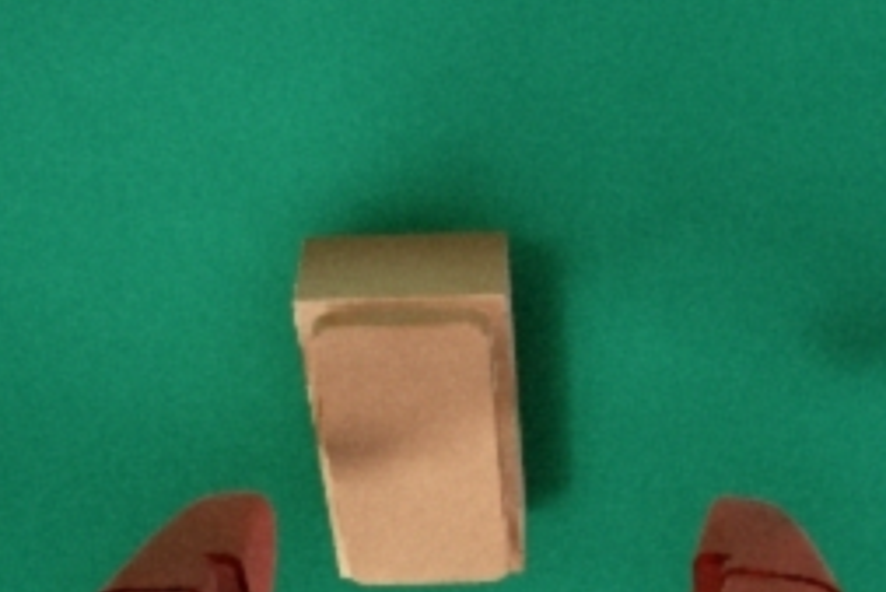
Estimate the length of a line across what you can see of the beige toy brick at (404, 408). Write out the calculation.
Actual size ≈ 1.6 cm
Endpoints: (312, 415), (518, 400)
Apparent size = √((518 - 312)² + (415 - 400)²) = 207 px
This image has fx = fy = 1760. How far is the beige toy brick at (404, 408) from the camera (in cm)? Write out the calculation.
Depth = focal length · actual size / apparent size = 1760 · 1.6 / 207 = 13.6 cm
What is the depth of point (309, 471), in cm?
15.3
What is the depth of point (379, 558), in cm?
14.6
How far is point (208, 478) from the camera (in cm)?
15.3
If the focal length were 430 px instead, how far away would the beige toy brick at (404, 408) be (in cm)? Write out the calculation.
Depth = focal length · actual size / apparent size = 430 · 1.6 / 207 = 3.3 cm
